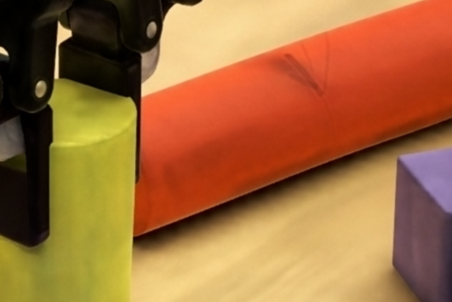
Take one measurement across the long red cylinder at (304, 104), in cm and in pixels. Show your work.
Physical size ≈ 3.9 cm
Edges: (282, 46), (325, 161)
Size in pixels = √((325 − 282)² + (161 − 46)²) = 123 px
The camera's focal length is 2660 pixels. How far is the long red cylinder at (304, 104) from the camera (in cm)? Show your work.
Depth = focal length × physical size / size in pixels = 2660 × 3.9 / 123 = 84.3 cm
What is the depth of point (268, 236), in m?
0.813
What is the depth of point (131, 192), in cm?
66.8
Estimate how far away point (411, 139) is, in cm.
86.9
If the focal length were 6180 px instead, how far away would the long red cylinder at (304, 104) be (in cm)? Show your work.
Depth = focal length × physical size / size in pixels = 6180 × 3.9 / 123 = 196.0 cm
